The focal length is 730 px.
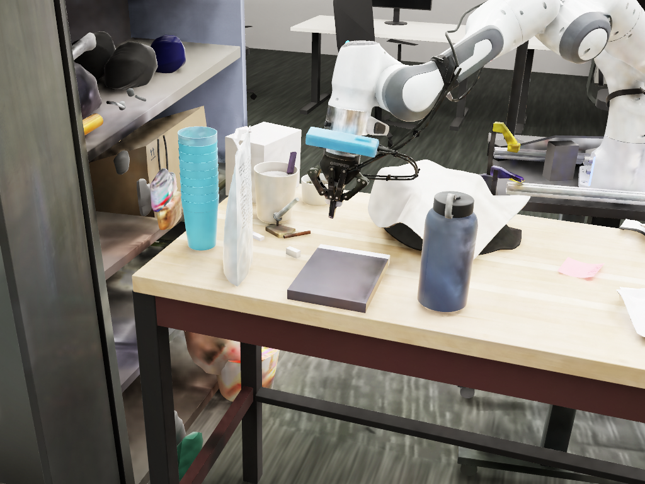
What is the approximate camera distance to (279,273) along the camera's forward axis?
1.435m

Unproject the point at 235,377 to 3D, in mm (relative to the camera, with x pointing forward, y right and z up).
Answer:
(2595, -310, -483)

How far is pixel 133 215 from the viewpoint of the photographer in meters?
2.222

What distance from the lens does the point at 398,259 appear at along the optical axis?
4.933 ft

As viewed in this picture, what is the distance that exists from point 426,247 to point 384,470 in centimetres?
132.2

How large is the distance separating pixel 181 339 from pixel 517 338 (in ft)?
6.455

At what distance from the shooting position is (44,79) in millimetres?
1491

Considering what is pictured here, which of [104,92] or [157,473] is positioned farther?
[104,92]

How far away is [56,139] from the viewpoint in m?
1.564

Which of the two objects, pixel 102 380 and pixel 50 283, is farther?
pixel 102 380

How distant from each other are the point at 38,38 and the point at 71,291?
570 mm

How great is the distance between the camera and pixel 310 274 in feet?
4.560

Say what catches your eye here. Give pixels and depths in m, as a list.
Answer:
- pouch (237, 205): 1.299 m
- dark water bottle (439, 260): 1.263 m
- blue cup (188, 165): 1.422 m
- dark flat box (315, 283): 1.359 m

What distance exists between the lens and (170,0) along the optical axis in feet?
8.155

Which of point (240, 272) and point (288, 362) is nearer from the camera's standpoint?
point (240, 272)

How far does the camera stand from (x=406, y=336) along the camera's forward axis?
128.3cm

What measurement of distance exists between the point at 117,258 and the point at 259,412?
0.643 m

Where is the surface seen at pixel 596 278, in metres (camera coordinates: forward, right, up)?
(1.458, 0.551, -0.073)
